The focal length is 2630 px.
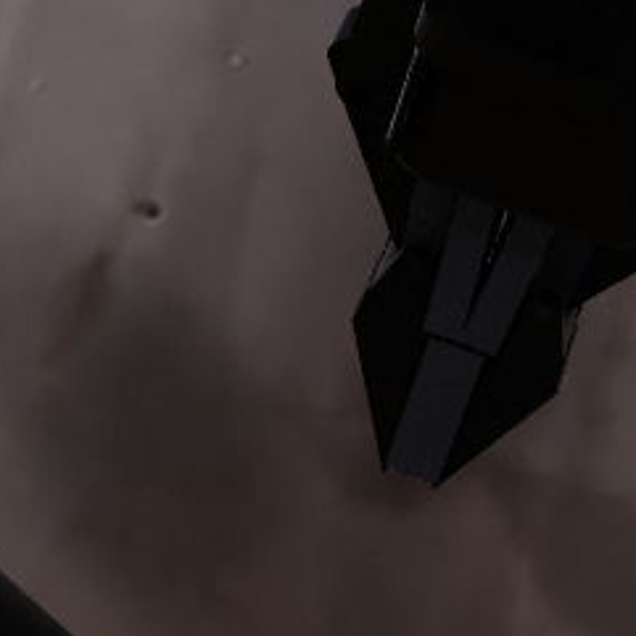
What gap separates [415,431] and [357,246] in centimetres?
6.7

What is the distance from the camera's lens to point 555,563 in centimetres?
59.3

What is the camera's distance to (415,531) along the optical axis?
0.593 meters

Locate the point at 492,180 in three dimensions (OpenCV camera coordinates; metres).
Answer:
(0.026, -0.021, 0.397)

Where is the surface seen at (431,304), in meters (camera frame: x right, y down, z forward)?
(0.023, -0.003, 0.546)

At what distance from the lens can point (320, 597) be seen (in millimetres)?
586

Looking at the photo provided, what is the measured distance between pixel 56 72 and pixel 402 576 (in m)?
0.147

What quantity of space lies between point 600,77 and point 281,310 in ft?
0.774

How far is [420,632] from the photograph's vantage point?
585 mm

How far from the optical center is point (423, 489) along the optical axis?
1.959 feet

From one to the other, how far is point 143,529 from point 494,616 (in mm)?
80

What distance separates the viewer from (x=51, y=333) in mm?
604

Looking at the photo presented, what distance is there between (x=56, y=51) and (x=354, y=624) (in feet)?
0.514

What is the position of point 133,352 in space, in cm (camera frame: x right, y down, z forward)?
(-4.2, 0.8, 60.4)

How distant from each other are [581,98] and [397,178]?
0.516ft

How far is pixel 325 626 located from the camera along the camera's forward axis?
0.584 metres

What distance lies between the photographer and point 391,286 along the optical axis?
547 mm

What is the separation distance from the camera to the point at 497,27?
385mm
